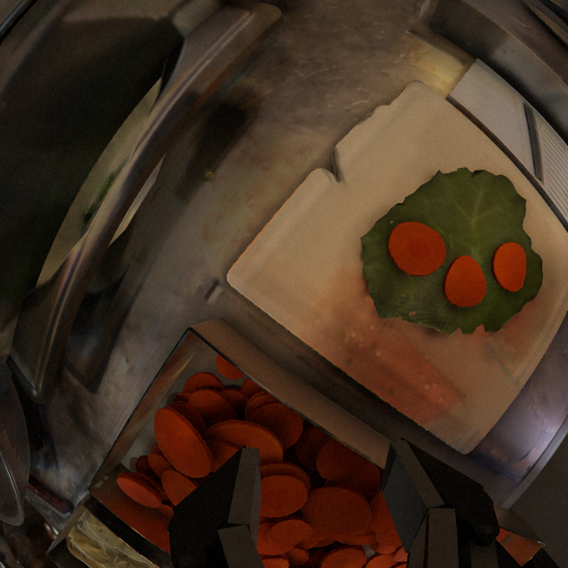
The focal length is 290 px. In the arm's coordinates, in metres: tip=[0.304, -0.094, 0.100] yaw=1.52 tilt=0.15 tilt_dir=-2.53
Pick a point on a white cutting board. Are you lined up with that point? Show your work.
White cutting board: at (466, 378)
Where the gripper would land: (320, 402)
Gap right in the picture ≈ 0.097 m
Gap up in the picture ≈ 0.013 m
Picture right, in the arm's axes = (cos(yaw), sin(yaw)) = (cos(1.52), sin(1.52)) = (0.051, 0.999)
Picture up, in the arm's axes = (-sin(yaw), cos(yaw)) = (-0.999, 0.051)
Move = gap right × picture right + gap up × picture up = 0.097 × (0.051, 0.999) + 0.013 × (-0.999, 0.051) = (-0.008, 0.098) m
Goal = tip + move = (0.304, -0.094) + (-0.008, 0.098) = (0.296, 0.004) m
Distance to move = √((-0.008)² + 0.098²) = 0.098 m
Lined up (within 0.02 m)? 0.098 ≥ 0.02, so no
